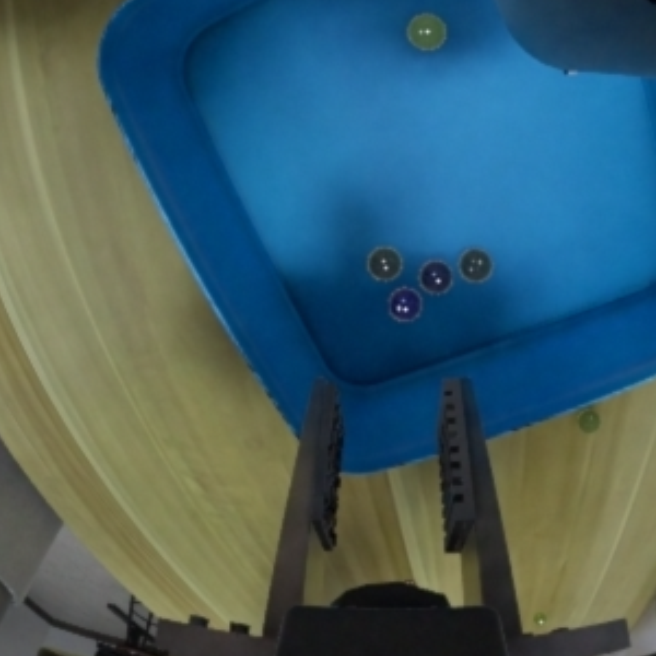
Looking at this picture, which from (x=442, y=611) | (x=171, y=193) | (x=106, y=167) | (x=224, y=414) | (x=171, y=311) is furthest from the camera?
(x=224, y=414)

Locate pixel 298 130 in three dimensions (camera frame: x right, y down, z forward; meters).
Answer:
(-0.014, -0.080, 0.166)

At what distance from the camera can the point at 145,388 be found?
24.4 centimetres

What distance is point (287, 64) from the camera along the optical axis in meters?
0.153

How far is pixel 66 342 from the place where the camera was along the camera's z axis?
0.237m

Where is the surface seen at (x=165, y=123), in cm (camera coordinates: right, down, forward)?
(-6.1, -7.3, 13.9)

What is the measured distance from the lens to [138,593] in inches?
15.86

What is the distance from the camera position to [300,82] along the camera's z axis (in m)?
0.156

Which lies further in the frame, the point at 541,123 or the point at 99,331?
the point at 99,331

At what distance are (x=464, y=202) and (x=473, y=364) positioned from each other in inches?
2.96

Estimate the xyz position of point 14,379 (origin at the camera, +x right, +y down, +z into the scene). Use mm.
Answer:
(-231, 36, 262)

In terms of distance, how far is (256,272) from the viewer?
0.178 m

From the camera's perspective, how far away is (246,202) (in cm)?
18.3

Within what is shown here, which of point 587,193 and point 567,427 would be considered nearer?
point 587,193

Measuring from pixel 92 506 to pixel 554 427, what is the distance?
365 mm

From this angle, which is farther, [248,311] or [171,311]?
[171,311]

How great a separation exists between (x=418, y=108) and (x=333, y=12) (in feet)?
0.175

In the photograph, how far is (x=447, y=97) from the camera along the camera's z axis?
151 mm

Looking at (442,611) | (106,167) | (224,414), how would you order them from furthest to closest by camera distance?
(224,414)
(106,167)
(442,611)

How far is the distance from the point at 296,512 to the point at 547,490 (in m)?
0.235

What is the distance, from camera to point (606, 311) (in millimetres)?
177

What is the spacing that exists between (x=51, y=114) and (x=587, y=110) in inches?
9.87

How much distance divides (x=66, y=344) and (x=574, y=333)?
0.282m
